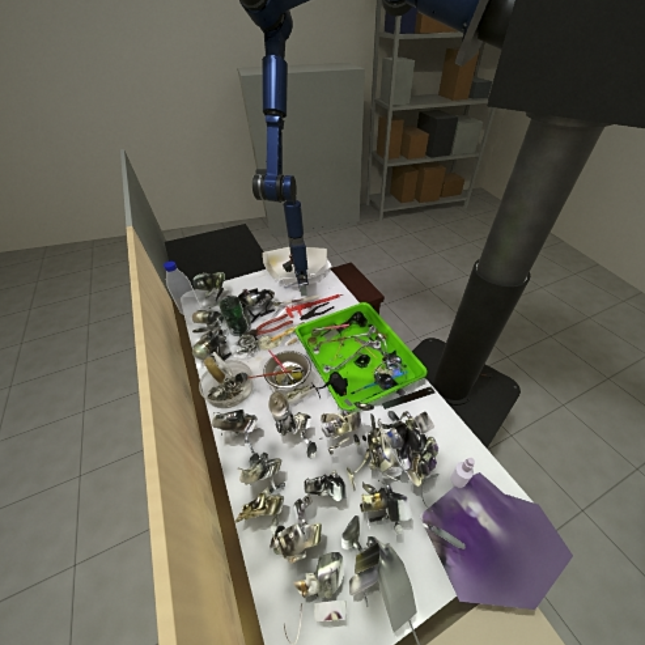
> Is the separation between the point at (5, 619) and the camera under 700 millimeters? (Y/N)
N
> Is the point at (416, 318) nearer to the camera than the silver reel at (322, 584), or the other way round?
the silver reel at (322, 584)
> Is the purple hexagonal sheet at (520, 569) at less than 290 millimeters from the camera? (Y/N)
N
> Pick the farther one: the shiny metallic fitting at (428, 465) or the point at (66, 402).
the point at (66, 402)
> checking depth order, the grey reel at (221, 420) or the green plastic tray at (351, 372) nearer the camera?
the grey reel
> What is the Euclidean distance between the green plastic tray at (351, 372) and the shiny metallic fitting at (428, 465) in millimetres?
379 millimeters
> what is distance of the point at (280, 283) to the camera
(in millimetres)
1311 millimeters
> Determine whether the point at (628, 582) or the point at (486, 503) is closer to the camera.
the point at (486, 503)
